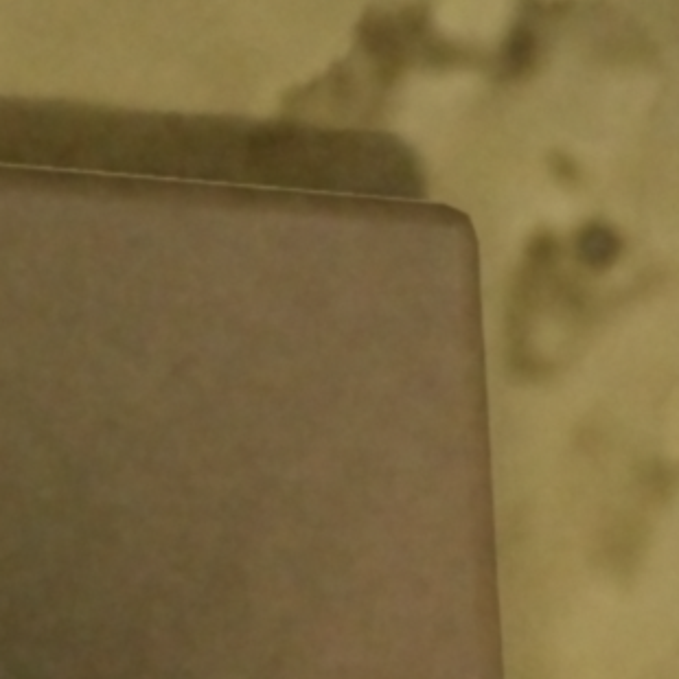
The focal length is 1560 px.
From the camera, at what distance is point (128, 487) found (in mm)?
188

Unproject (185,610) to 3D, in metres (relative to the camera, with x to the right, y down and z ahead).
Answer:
(-0.019, 0.033, 0.187)

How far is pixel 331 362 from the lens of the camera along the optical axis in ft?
0.63

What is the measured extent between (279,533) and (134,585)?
0.061ft

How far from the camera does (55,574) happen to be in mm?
185

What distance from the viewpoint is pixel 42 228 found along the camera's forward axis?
0.19 m

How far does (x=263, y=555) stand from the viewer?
0.19 m

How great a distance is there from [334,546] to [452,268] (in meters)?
0.04

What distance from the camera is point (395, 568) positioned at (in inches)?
7.54

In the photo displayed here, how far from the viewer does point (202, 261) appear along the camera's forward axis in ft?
0.63

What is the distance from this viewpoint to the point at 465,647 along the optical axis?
0.630 ft

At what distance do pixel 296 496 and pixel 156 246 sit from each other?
35mm

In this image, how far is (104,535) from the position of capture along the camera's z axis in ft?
0.61

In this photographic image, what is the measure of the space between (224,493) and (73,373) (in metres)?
0.02

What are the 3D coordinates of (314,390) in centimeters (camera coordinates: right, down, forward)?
(-0.3, 0.6, 19.2)

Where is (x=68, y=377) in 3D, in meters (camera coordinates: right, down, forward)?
(-0.032, 0.005, 0.188)
